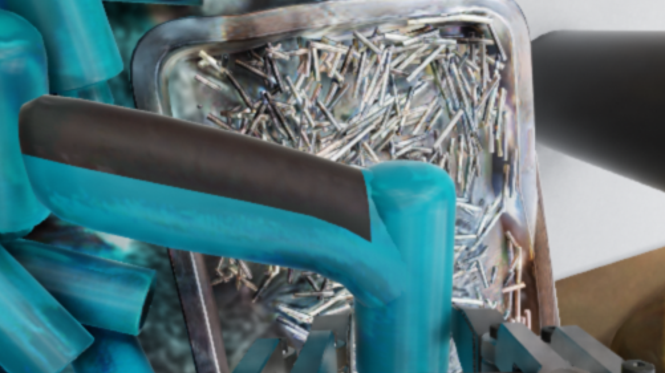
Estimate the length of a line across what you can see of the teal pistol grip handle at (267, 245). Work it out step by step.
True size ≈ 12.1 cm
Edge pixels: (41, 204), (452, 279)
Size in pixels = √((452 - 41)² + (279 - 204)²) = 418 px
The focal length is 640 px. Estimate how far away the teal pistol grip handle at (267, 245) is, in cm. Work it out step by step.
Depth = focal length × true size / size in pixels = 640 × 12.1 / 418 = 18.5 cm
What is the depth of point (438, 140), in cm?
30.2
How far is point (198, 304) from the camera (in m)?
0.285
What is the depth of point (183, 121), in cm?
18.5
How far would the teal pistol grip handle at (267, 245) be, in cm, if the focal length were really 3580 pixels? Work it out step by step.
Depth = focal length × true size / size in pixels = 3580 × 12.1 / 418 = 103.6 cm
